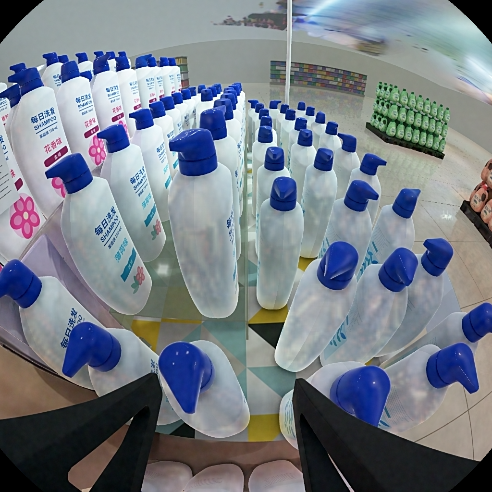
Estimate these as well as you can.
[request] how far is the hand from the white pump bottle at (216,255) at the finger tips
I need it in millimeters. Digits only.
[reply] 140
[request] Does the end effector need a leftward or rightward shift to align with the spot at (292,374)?
[reply] right
[request] sideways move needed to align with the spot at (72,314), in millimeters? Digits only. Positive means right.
[reply] -171
[request] How far are the tips of the gripper jaws from the spot at (64,336), in millimeters? Digits only.
[reply] 186
[request] After a 85 mm push forward along its pointing axis, is the end effector still shy of the spot at (292,374)? True or false?
[reply] True.
